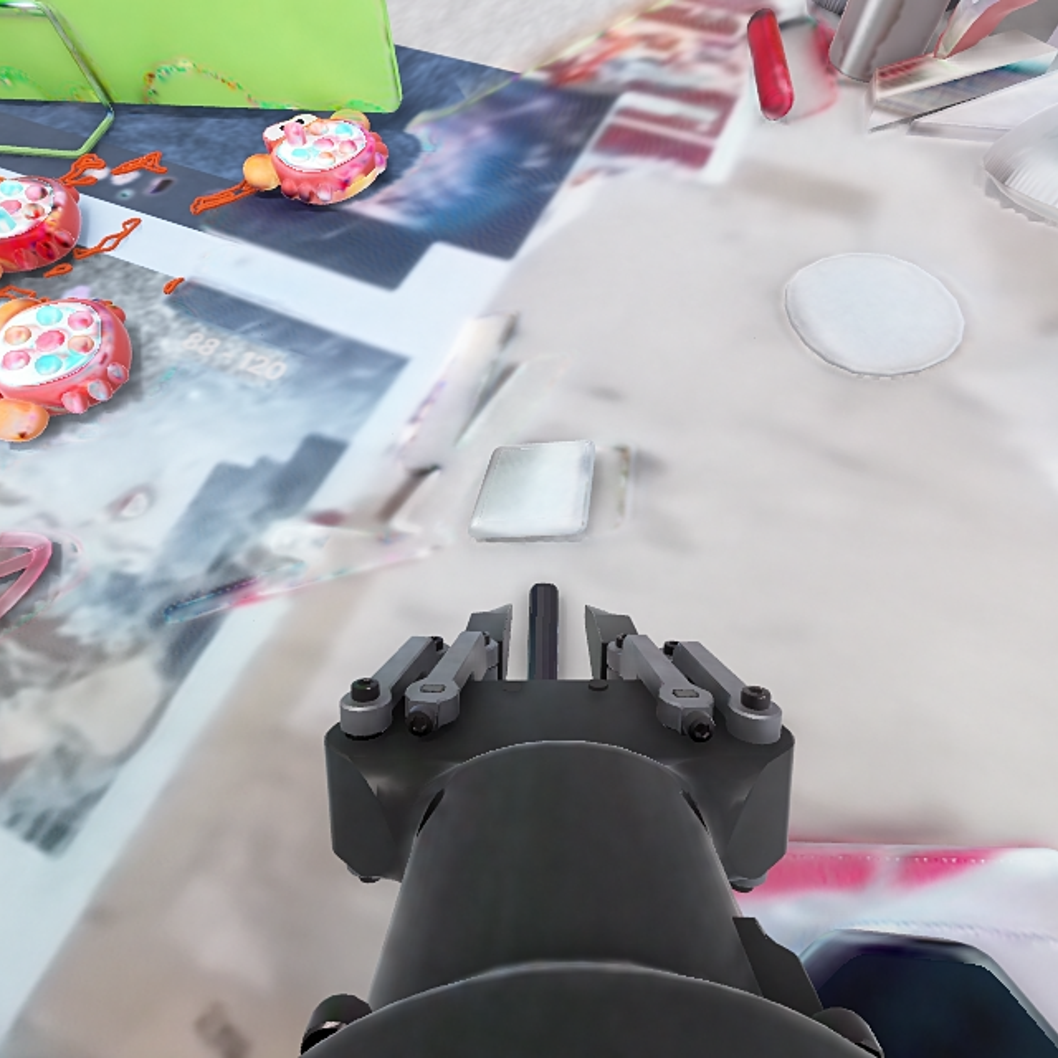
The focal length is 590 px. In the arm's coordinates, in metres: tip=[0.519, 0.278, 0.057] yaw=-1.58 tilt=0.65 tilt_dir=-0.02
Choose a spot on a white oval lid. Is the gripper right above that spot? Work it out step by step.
White oval lid: pixel (838, 318)
Spot straight below the gripper: (544, 652)
Gap right in the image ≈ 0.201 m
Gap up in the image ≈ 0.242 m
Image right, in the arm's axes = (cos(yaw), sin(yaw)) = (cos(-1.58), sin(-1.58)) = (-0.009, -1.000)
Image up, in the arm's axes = (-sin(yaw), cos(yaw)) = (1.000, -0.009)
Move = gap right × image right + gap up × image up = 0.201 × (-0.009, -1.000) + 0.242 × (1.000, -0.009) = (0.240, -0.203) m
New position = tip + move = (0.519, 0.278) + (0.240, -0.203) = (0.759, 0.075) m
Distance to move = √(0.240² + (-0.203)²) = 0.314 m
Lined up (within 0.02 m)? 0.314 ≥ 0.02, so no
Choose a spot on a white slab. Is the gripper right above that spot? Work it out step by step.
White slab: pixel (506, 503)
Spot straight below the gripper: (544, 652)
Gap right in the image ≈ -0.022 m
Gap up in the image ≈ 0.084 m
Image right, in the arm's axes = (cos(yaw), sin(yaw)) = (cos(-1.58), sin(-1.58)) = (-0.009, -1.000)
Image up, in the arm's axes = (-sin(yaw), cos(yaw)) = (1.000, -0.009)
Move = gap right × image right + gap up × image up = -0.022 × (-0.009, -1.000) + 0.084 × (1.000, -0.009) = (0.084, 0.021) m
New position = tip + move = (0.519, 0.278) + (0.084, 0.021) = (0.603, 0.299) m
Distance to move = √(0.084² + 0.021²) = 0.087 m
Lined up (within 0.02 m)? 0.087 ≥ 0.02, so no
